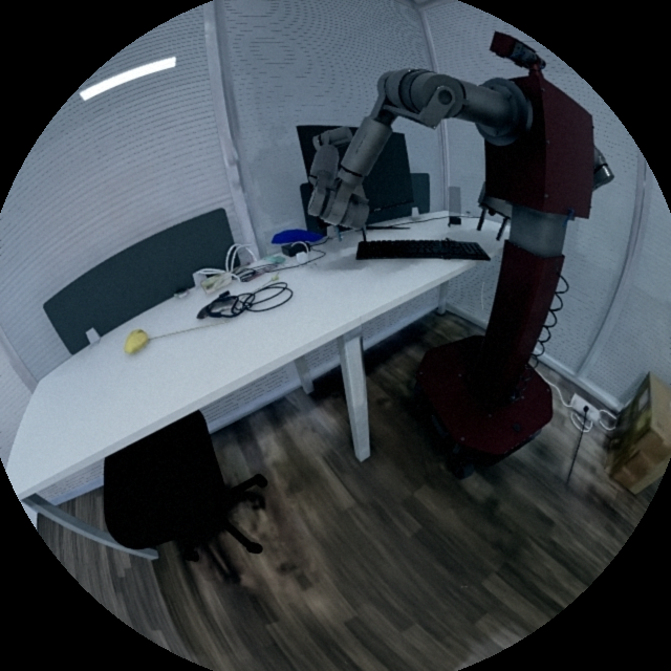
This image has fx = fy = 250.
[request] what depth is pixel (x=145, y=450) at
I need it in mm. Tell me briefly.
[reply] 565 millimetres from the camera.
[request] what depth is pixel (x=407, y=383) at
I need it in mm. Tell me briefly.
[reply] 1267 millimetres from the camera.
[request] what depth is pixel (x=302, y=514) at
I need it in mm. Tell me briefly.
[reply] 791 millimetres from the camera.
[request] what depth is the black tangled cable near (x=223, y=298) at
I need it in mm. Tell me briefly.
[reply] 622 millimetres from the camera.
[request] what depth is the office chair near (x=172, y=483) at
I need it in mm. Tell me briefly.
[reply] 483 millimetres from the camera.
